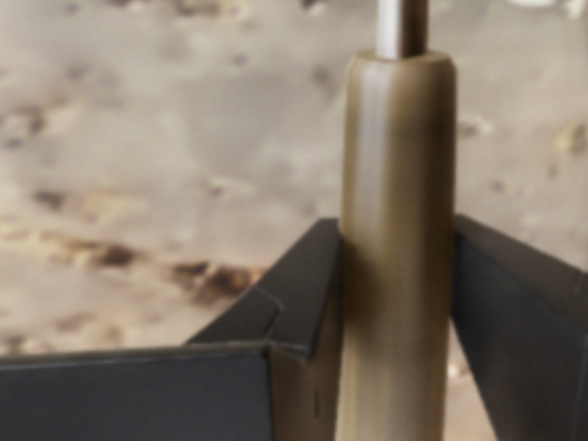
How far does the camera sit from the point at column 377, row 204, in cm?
8.7cm
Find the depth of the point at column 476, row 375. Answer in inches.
3.6in
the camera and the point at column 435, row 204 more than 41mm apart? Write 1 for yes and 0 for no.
1
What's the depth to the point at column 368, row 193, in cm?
8.8cm
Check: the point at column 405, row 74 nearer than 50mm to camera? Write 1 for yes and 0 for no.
0
